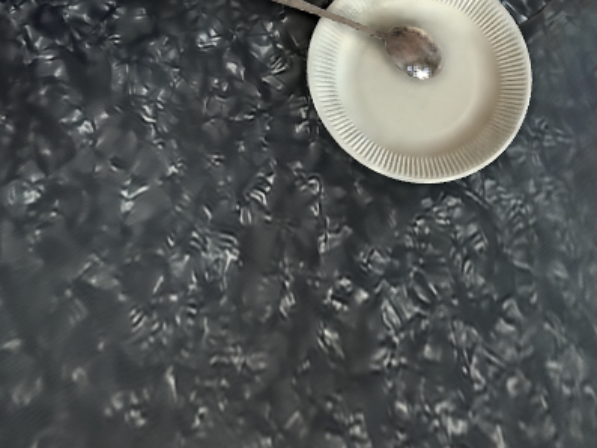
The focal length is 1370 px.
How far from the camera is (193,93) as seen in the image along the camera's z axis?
3.586ft

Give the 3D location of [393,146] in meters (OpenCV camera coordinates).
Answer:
(0.076, -0.062, 1.098)

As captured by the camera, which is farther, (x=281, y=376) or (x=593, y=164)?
(x=593, y=164)

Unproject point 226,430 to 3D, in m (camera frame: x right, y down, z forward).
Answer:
(-0.055, 0.157, 1.033)

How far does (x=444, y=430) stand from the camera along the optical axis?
1.053 meters

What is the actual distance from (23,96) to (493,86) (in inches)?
14.89

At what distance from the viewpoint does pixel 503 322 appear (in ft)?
3.542

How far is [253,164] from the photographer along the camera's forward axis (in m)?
1.085

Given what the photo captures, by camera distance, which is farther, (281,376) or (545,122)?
(545,122)

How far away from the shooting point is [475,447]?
1.053 metres

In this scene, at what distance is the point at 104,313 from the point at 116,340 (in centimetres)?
2.3

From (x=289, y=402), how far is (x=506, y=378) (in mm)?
172

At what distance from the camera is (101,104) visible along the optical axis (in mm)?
1082

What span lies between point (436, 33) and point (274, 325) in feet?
0.915

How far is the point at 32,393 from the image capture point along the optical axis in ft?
3.353

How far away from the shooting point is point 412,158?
1094mm
